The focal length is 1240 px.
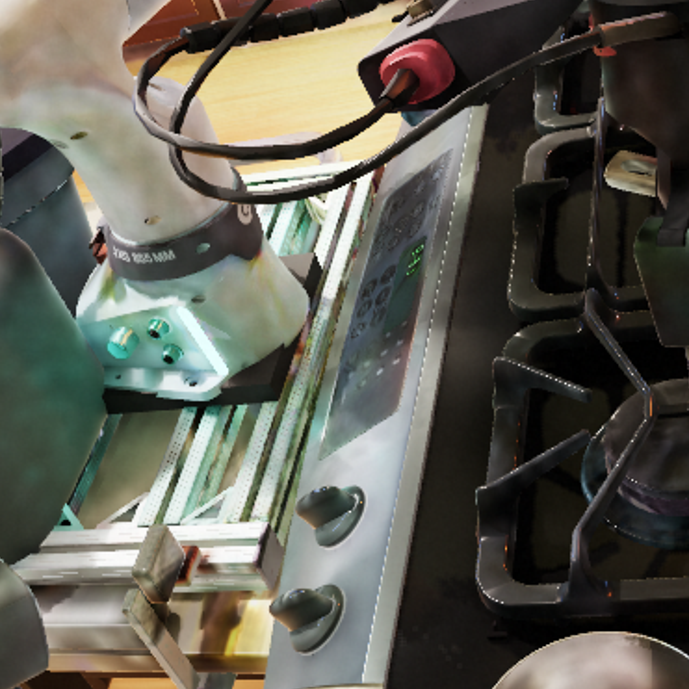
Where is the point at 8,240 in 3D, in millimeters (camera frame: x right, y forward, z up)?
(-267, 1007, 82)

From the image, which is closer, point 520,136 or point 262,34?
point 262,34

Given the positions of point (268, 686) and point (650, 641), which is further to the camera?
point (268, 686)

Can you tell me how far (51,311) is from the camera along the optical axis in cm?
103.0

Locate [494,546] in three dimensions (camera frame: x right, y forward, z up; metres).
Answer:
(0.084, 0.684, -0.113)

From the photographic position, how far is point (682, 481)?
2.204 ft

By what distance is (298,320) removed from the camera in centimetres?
107.8

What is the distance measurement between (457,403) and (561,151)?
0.251 m

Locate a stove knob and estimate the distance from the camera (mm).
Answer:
(296, 611), 735 mm

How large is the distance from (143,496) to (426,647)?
1.298 ft

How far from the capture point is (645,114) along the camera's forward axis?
1.454 ft

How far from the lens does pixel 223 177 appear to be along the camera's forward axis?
99.6 cm

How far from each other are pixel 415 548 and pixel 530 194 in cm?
28.4

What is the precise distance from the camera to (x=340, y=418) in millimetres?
902

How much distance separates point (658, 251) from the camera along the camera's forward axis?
1.421 feet

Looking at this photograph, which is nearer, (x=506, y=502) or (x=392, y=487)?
(x=506, y=502)

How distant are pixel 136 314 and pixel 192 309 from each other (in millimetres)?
57

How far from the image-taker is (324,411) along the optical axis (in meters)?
0.935
